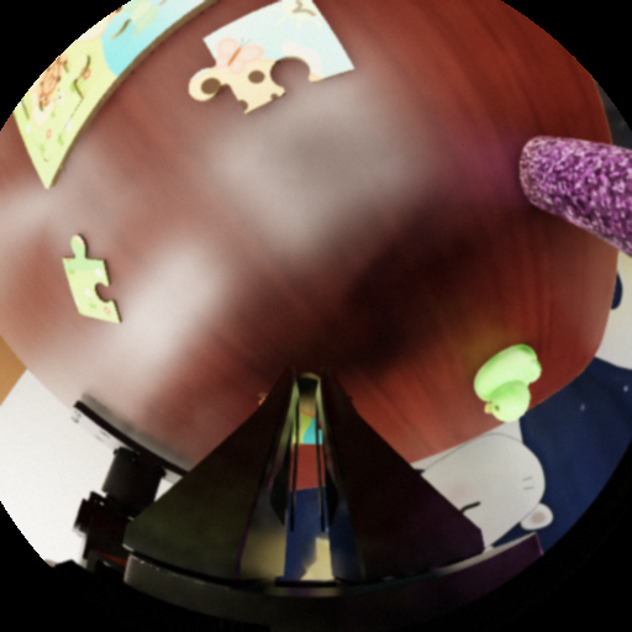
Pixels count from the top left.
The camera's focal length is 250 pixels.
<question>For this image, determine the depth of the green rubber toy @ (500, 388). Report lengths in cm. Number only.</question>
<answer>12.2</answer>
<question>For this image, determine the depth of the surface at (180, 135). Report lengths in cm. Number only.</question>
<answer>6.9</answer>
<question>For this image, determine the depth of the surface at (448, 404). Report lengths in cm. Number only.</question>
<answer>15.9</answer>
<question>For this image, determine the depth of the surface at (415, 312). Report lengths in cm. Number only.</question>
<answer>11.4</answer>
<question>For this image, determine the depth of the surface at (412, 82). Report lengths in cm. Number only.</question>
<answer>5.8</answer>
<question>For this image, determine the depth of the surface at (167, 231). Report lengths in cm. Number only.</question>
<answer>9.2</answer>
